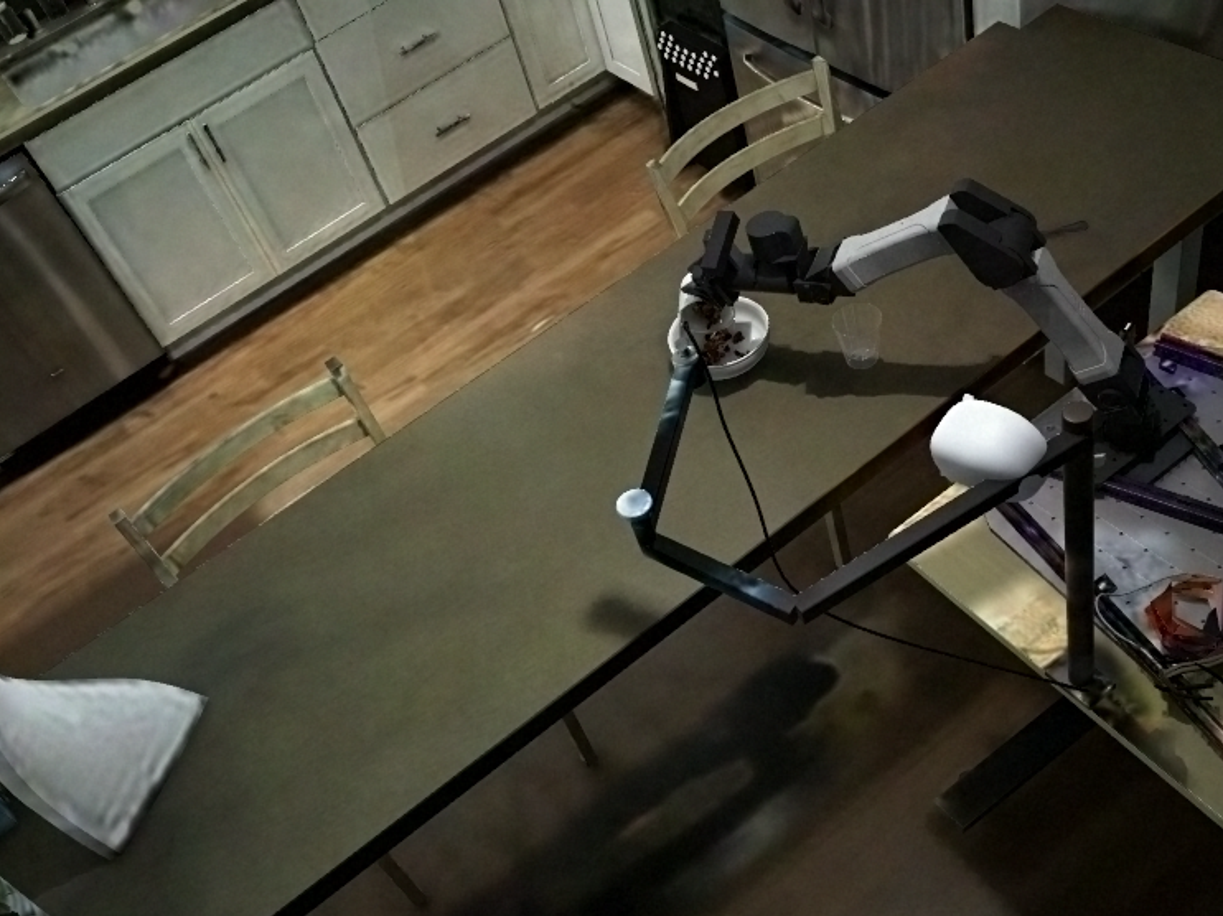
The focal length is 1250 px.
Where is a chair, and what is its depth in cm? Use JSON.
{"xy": [231, 443], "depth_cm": 222.3}
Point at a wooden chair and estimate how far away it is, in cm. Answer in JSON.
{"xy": [801, 134], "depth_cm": 257.1}
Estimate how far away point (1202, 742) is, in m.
1.500
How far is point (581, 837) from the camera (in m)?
2.567
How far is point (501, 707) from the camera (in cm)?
171.9
